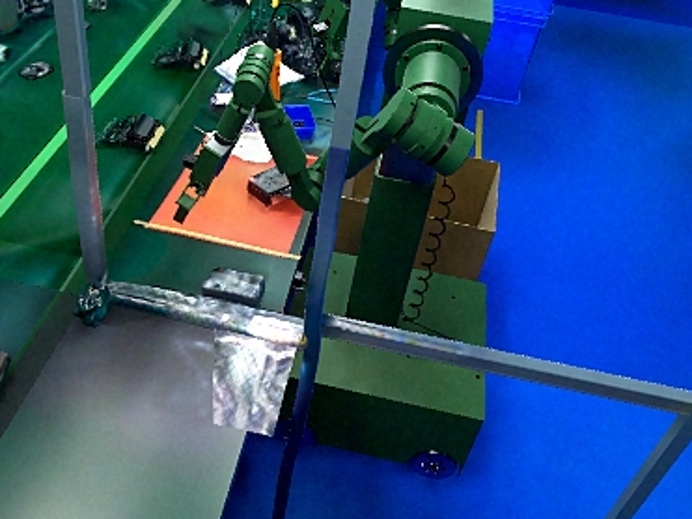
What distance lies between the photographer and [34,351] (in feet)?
4.49

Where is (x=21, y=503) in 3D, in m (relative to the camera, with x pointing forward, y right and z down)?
(1.143, -0.517, 0.388)

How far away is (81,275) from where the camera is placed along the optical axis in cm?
153.9

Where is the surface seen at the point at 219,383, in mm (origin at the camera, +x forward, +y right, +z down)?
(1369, -238, 232)

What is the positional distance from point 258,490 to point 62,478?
93.3 cm

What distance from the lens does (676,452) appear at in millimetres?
1520

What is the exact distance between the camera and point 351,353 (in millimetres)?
2048

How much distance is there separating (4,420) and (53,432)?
8.9cm

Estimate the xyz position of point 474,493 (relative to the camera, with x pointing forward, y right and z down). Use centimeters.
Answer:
(214.6, 36.5, 67.0)

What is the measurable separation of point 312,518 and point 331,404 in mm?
317

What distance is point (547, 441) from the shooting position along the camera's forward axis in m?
2.33

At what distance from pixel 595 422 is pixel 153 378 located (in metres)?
1.58

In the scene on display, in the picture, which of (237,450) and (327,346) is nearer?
(237,450)

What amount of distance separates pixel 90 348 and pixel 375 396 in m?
0.82

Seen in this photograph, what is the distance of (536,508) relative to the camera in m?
2.14

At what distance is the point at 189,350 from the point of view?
142.9 centimetres

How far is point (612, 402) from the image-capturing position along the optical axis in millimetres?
2486

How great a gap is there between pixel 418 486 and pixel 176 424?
104.3cm

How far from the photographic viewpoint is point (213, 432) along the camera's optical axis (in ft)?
4.26
